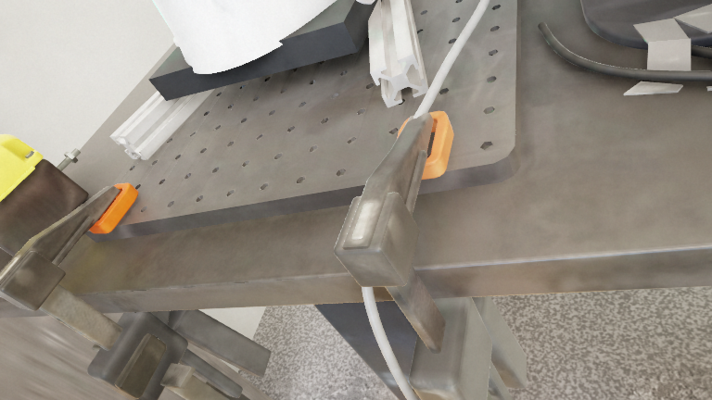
The clamp located at (133, 358) sits deeper in the scene than pixel (692, 156), by 14.0 centimetres.
Pixel (315, 340) lies at roughly 116.4 centimetres from the camera.
Seen from the camera, pixel (659, 99) lies at a depth of 20.7 centimetres.
Pixel (489, 31) lies at roughly 28.1 centimetres from the camera.
